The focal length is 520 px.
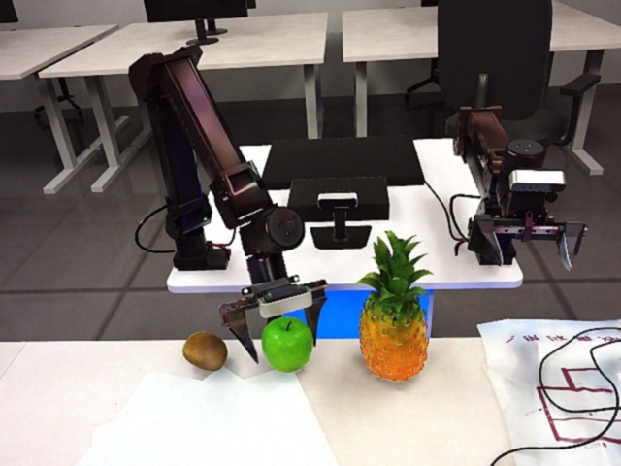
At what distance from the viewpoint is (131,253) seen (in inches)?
100.01

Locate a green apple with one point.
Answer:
(277, 342)

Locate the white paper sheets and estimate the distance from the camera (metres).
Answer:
(222,402), 0.762 metres

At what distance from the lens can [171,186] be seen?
952 mm

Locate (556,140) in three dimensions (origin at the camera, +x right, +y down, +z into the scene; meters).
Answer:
(1.076, -0.405, 2.296)

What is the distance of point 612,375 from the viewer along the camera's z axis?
732 mm

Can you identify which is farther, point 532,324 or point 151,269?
point 151,269

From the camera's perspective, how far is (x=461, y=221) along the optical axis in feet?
3.812

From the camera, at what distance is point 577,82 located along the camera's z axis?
2.151 metres

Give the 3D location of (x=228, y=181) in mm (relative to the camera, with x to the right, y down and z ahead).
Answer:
(-120, -76, 767)

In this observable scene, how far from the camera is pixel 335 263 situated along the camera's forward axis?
105.3cm

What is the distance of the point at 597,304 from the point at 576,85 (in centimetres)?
87.0

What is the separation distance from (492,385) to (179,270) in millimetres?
626

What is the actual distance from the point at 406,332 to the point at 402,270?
0.089 m

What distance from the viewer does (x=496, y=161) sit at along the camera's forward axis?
0.916m

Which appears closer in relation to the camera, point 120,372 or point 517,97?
point 120,372

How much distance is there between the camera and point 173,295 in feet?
7.324

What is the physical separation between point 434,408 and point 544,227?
31.8cm

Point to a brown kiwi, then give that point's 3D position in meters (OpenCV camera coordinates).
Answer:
(198, 352), at (-0.169, 0.180, 0.789)

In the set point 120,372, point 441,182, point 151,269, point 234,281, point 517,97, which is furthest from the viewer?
point 151,269

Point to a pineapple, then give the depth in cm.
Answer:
[402,318], 72.3 cm
